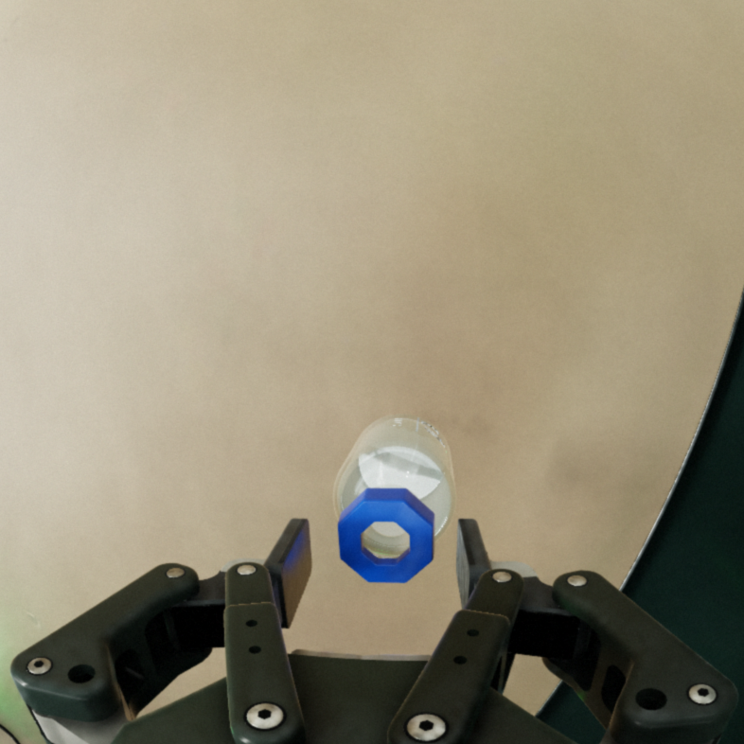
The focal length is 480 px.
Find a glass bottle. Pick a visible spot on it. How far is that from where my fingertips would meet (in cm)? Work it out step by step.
Where the fingertips would meet: at (383, 541), depth ≈ 16.0 cm
Glass bottle: at (414, 486), depth ≈ 18.8 cm
Ahead = object depth - fingertip depth = 18.8 - 16.0 = 2.8 cm
Right of the fingertips ≈ 1.1 cm
Down from the fingertips ≈ -1.3 cm
Total distance = sqrt(ahead^2 + right^2 + down^2) = sqrt(2.8^2 + 1.1^2 + (-1.3)^2) = 3.3 cm
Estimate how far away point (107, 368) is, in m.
0.267
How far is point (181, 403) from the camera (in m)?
0.268
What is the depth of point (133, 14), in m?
0.245
